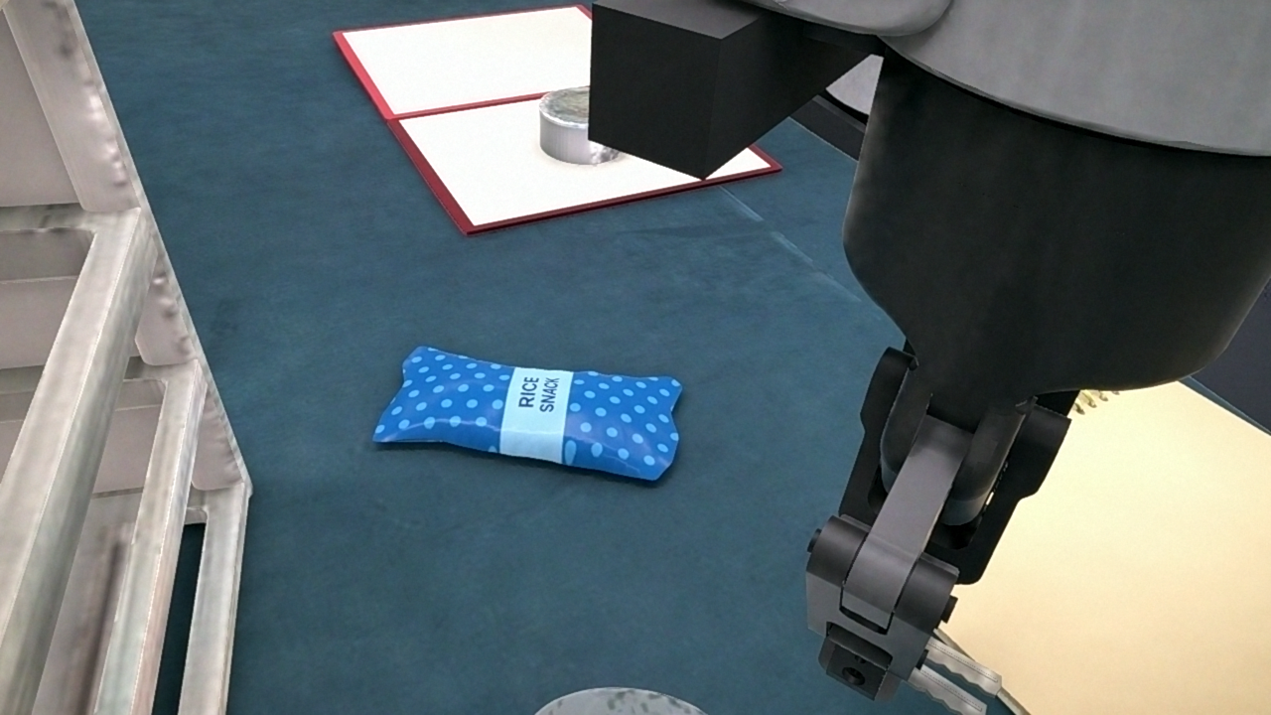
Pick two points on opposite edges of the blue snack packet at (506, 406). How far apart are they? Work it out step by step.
Actual size ≈ 12.3 cm
Opposite edges: (399, 391), (675, 430)
Apparent size = sqrt((675 - 399)^2 + (430 - 391)^2) = 279 px
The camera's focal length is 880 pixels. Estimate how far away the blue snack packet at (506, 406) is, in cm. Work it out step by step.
Distance = focal length * actual size / apparent size = 880 * 12.3 / 279 = 38.8 cm
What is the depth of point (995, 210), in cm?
13.8
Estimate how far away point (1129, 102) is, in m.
0.115
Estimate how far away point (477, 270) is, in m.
0.481
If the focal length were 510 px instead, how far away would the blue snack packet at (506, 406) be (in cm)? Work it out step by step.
Distance = focal length * actual size / apparent size = 510 * 12.3 / 279 = 22.5 cm
